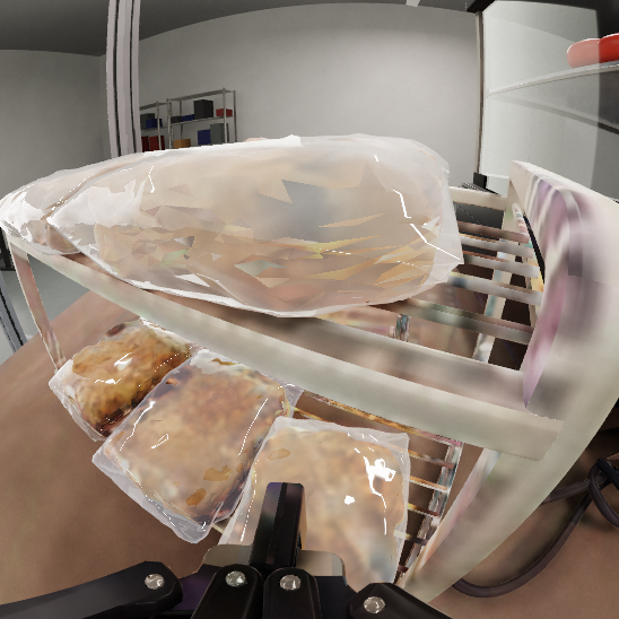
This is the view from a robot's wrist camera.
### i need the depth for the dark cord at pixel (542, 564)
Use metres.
The dark cord at pixel (542, 564) sits about 0.107 meters away.

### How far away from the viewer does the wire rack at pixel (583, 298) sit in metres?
The wire rack at pixel (583, 298) sits about 0.026 meters away.

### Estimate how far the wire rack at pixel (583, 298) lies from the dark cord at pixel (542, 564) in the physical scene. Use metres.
Best guess: 0.187 meters.

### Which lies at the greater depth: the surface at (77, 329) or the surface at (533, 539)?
My answer is the surface at (77, 329).

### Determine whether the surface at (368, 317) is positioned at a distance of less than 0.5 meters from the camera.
yes

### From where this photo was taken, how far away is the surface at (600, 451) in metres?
It's 0.165 meters away.

